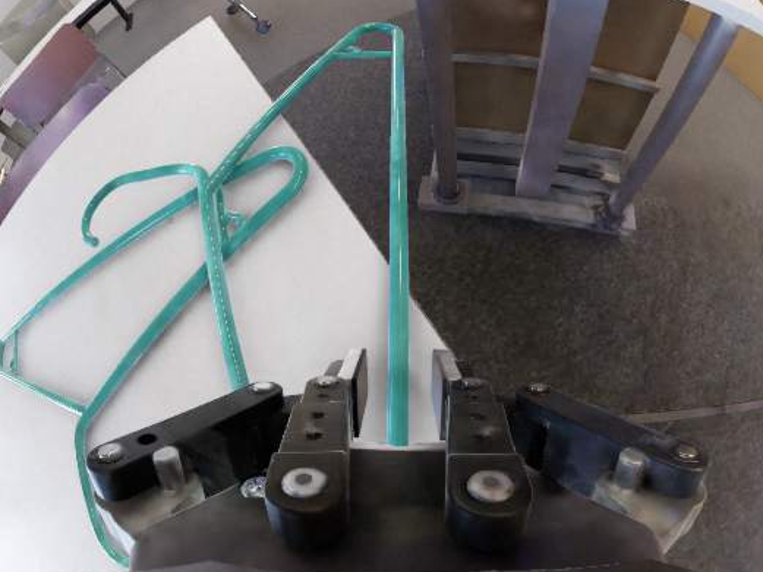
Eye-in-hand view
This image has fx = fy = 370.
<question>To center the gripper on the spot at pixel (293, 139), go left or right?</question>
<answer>From what I can see, left.</answer>
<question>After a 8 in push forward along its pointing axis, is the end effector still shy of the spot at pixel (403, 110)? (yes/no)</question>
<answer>No</answer>
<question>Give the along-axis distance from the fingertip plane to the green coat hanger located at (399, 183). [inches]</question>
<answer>2.2 in along the approach axis.</answer>
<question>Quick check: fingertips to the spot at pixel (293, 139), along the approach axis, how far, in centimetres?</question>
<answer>Still 9.1 cm.</answer>
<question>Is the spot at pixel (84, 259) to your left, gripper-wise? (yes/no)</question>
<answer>Yes</answer>
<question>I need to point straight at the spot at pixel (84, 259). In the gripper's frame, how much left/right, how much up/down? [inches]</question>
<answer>Shift 10.6 in left and 1.9 in up.</answer>
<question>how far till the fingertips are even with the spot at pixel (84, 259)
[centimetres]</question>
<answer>9.2 cm more.</answer>
